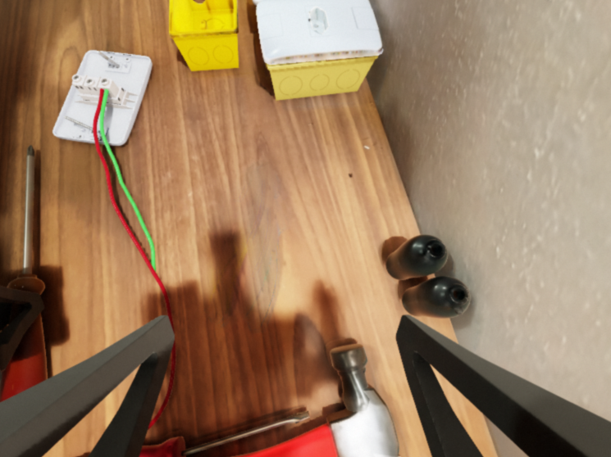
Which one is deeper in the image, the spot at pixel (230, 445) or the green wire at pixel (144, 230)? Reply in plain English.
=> Between the green wire at pixel (144, 230) and the spot at pixel (230, 445), the more distant from the lens is the green wire at pixel (144, 230).
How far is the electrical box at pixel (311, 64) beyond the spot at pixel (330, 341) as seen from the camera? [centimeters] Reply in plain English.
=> The electrical box at pixel (311, 64) is more remote from the camera than the spot at pixel (330, 341) by 5.7 centimetres.
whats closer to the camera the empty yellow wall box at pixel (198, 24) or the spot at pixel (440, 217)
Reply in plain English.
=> In the depth comparison of the empty yellow wall box at pixel (198, 24) and the spot at pixel (440, 217), the closer one is the spot at pixel (440, 217).
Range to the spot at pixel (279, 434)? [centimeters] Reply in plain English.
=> The camera is separated from the spot at pixel (279, 434) by 18.8 centimetres.
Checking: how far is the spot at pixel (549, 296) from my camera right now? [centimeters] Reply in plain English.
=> The depth of the spot at pixel (549, 296) is 15.5 centimetres.
